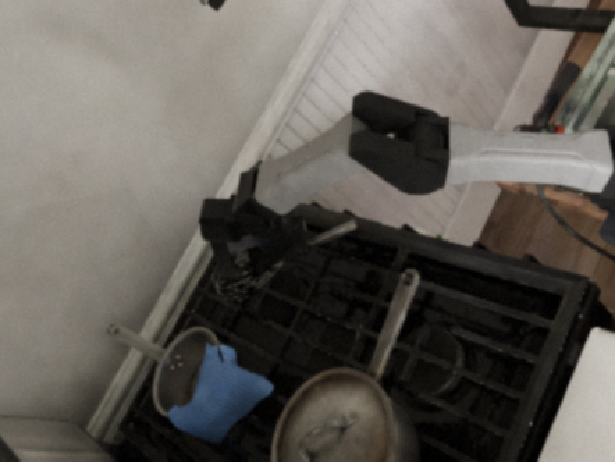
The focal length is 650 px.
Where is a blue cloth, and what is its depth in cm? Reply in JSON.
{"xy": [224, 408], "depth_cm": 104.0}
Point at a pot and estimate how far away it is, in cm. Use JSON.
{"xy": [394, 313], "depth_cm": 87.1}
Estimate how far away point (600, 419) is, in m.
0.79
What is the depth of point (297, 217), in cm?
107.7
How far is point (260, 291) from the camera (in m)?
1.25
